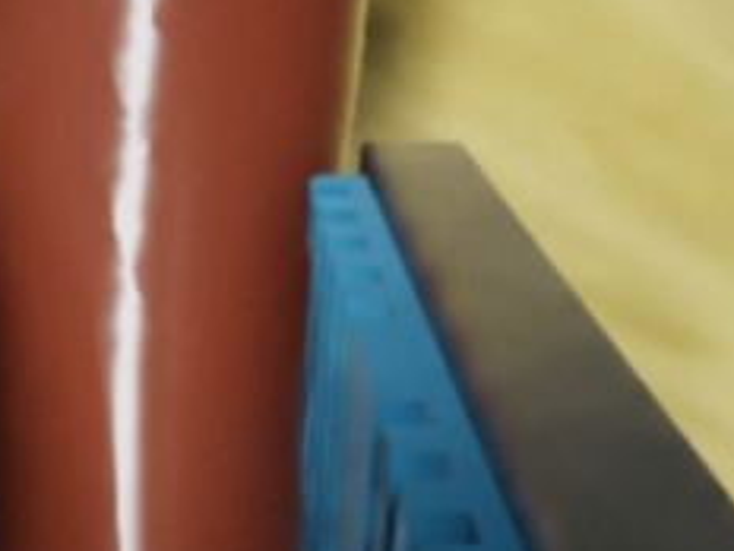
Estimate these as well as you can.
(1) What is the true 3D distance from the surface at 371,277 to the surface at 643,441? In m, please. Round it. Reply in plain English.
Solution: Straight-line distance, the surface at 371,277 to the surface at 643,441: 0.02 meters.
(2) Tell me how far into the scene the surface at 216,64 sits, measured from the camera. In m, please. Round it. Reply in plain English.
Solution: The surface at 216,64 has a depth from the camera of 0.07 meters.
(3) dist the surface at 283,435 to the surface at 216,64? In m, please. Round it. Reply in plain English.
Solution: The straight-line distance between the surface at 283,435 and the surface at 216,64 is 0.02 meters.
(4) which one closer to camera, the surface at 643,441 or the surface at 83,311? Reply in plain English.
Solution: Between the surface at 643,441 and the surface at 83,311, the lens is nearest to the surface at 643,441.
